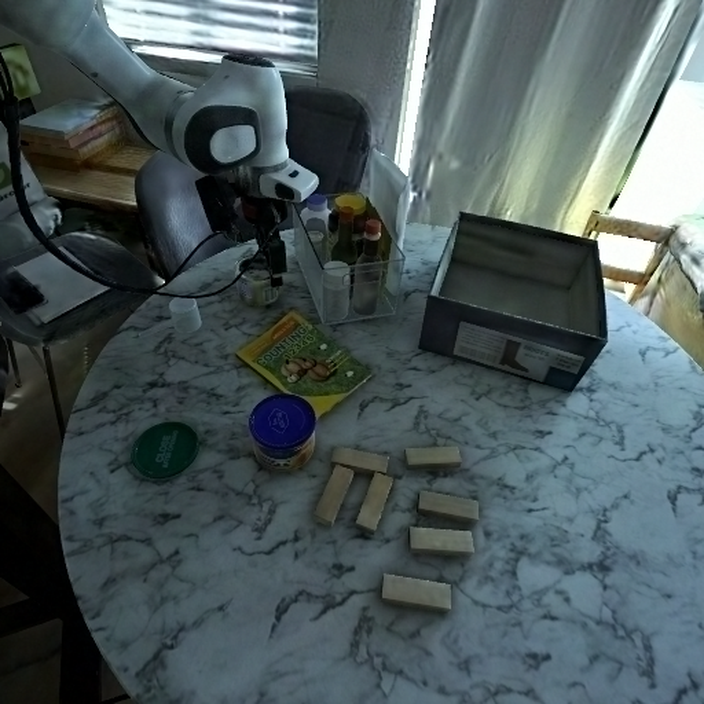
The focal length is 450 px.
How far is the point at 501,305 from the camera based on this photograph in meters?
0.88

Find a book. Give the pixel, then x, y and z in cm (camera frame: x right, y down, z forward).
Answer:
(277, 360), at (-12.3, 1.5, 73.2)

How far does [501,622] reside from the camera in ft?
1.61

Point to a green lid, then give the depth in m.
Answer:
(165, 443), 0.617 m

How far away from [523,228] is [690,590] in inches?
25.36

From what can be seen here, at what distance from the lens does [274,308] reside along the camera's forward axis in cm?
84.0

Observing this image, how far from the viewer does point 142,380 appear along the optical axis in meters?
0.70

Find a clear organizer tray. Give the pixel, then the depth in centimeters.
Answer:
(355,303), 79.5 centimeters

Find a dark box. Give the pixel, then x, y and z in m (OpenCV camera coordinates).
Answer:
(492, 315), at (0.217, -0.056, 0.688)

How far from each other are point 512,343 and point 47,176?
1952 millimetres

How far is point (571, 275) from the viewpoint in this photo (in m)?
0.92

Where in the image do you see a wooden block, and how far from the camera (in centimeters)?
(325, 510), 55.2 centimeters

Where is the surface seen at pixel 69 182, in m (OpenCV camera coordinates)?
(-1.117, -0.671, 1.769)

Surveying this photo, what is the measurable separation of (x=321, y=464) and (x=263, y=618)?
195mm

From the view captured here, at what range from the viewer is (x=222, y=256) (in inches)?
37.39

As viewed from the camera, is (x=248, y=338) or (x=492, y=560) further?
(x=248, y=338)

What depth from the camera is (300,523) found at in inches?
21.84

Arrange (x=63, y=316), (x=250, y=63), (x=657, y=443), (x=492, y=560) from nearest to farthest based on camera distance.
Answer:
(x=492, y=560) < (x=250, y=63) < (x=657, y=443) < (x=63, y=316)

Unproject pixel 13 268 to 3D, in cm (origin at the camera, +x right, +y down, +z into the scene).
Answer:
(-97.5, -23.9, 128.7)

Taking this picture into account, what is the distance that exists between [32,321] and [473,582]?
1268mm

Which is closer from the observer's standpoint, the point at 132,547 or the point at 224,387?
the point at 132,547

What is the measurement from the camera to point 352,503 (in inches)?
22.70
